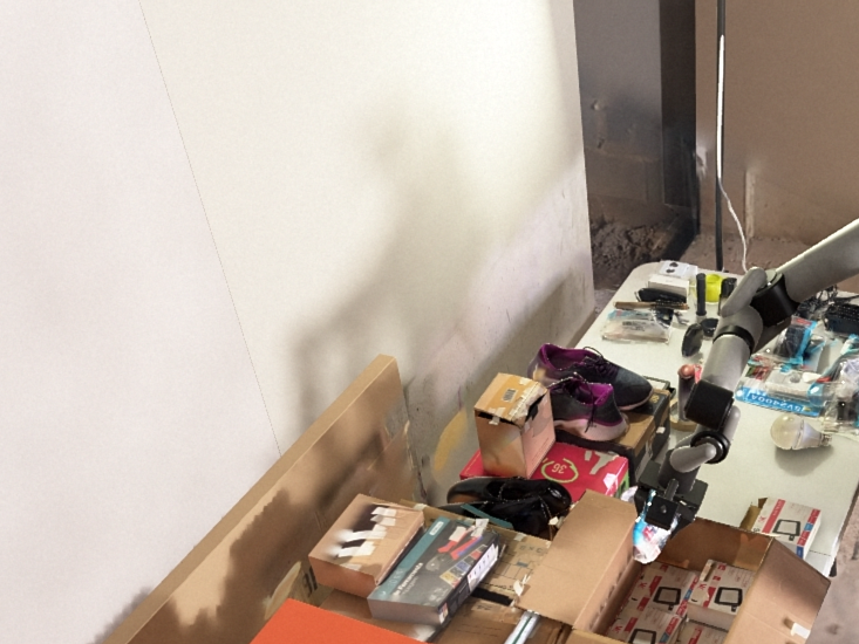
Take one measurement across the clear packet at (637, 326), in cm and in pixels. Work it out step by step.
True size ≈ 16.0 cm
Endpoints: (603, 325), (671, 328)
Apparent size = sqrt((671 - 603)^2 + (328 - 325)^2) = 68 px
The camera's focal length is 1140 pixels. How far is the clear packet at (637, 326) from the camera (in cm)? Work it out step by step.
Depth = focal length * true size / apparent size = 1140 * 16.0 / 68 = 268.2 cm
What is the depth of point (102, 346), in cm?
163.8
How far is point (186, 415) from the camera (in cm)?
183.1
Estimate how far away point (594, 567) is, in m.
1.848
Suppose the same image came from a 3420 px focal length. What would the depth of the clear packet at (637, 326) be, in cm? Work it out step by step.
Depth = focal length * true size / apparent size = 3420 * 16.0 / 68 = 804.7 cm
